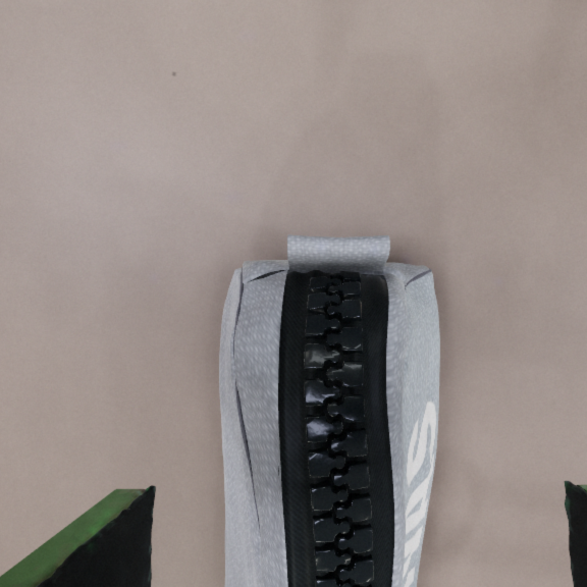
State the lateral offset of the spot at pixel (190, 138) with respect to the gripper tips.
left 6.1 cm

Q: how far are the fingertips from the grey zipper pouch?
3.6 cm

My hand camera: how far up or down to the spot at pixel (28, 360) from my aim?
up 2.9 cm

